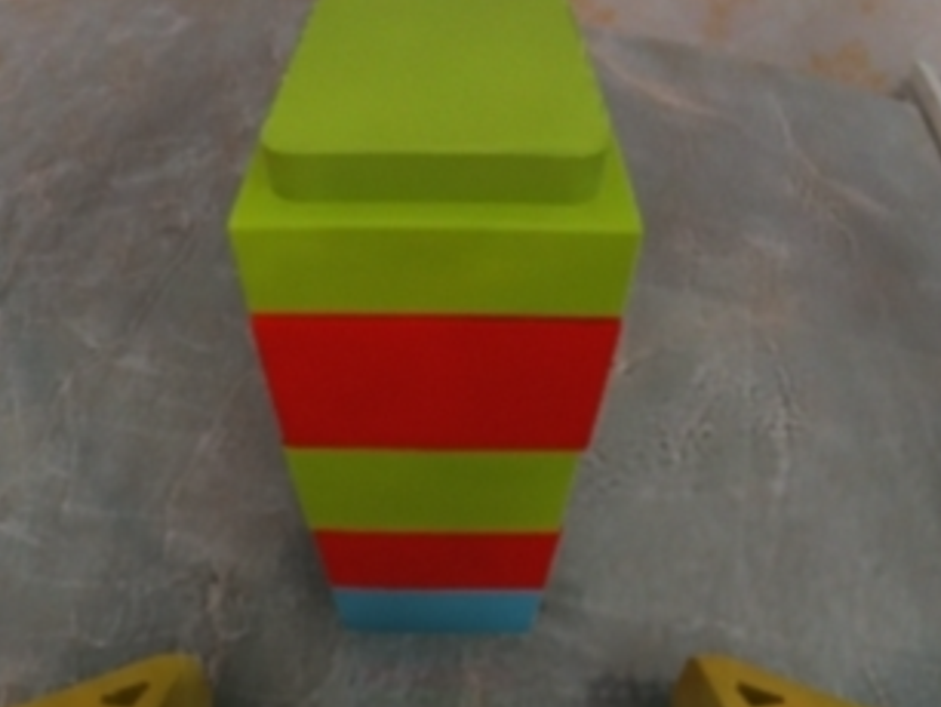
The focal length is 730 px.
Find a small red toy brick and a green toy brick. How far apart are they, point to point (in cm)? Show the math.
Small red toy brick: at (441, 407), depth ≈ 6.9 cm
Green toy brick: at (481, 481), depth ≈ 8.0 cm
Gap in the image plane ≈ 1.0 cm
Depth gap = 8.0 - 6.9 = 1.1 cm
Straight-line distance = sqrt(gap in the image plane^2 + depth gap^2) = sqrt(1.0^2 + 1.1^2) = 1.5 cm
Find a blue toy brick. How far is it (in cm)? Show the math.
Position in the image: (419, 610)
Opposite edges: (338, 609), (534, 612)
Apparent size = sqrt((534 - 338)^2 + (612 - 609)^2) = 196 px
Actual size ≈ 3.1 cm
Depth = focal length * actual size / apparent size = 730 * 3.1 / 196 = 11.5 cm
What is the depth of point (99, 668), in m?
0.111
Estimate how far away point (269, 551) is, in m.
0.128
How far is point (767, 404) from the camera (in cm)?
15.2
